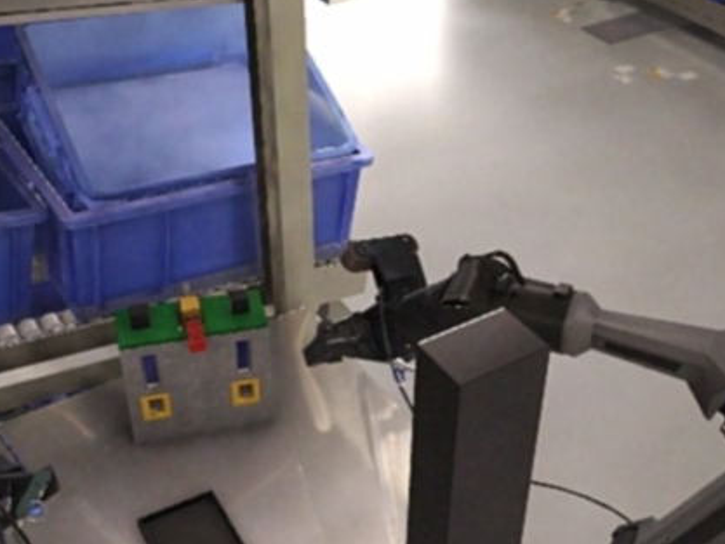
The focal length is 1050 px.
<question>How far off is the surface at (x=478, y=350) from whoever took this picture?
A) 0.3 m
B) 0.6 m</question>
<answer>B) 0.6 m</answer>
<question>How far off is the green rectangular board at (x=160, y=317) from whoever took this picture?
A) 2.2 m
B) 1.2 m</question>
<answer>B) 1.2 m</answer>
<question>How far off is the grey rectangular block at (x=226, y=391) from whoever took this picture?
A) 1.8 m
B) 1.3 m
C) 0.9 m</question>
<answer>B) 1.3 m</answer>
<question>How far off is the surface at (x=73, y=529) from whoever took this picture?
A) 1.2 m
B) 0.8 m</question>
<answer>A) 1.2 m</answer>
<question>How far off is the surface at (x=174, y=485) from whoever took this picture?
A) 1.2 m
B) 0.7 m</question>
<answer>A) 1.2 m</answer>
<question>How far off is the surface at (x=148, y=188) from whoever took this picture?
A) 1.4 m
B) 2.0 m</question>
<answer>A) 1.4 m</answer>
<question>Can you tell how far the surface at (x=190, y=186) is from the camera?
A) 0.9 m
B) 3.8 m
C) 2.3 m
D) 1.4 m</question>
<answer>D) 1.4 m</answer>
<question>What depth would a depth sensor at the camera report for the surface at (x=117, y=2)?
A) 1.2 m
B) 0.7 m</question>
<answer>A) 1.2 m</answer>
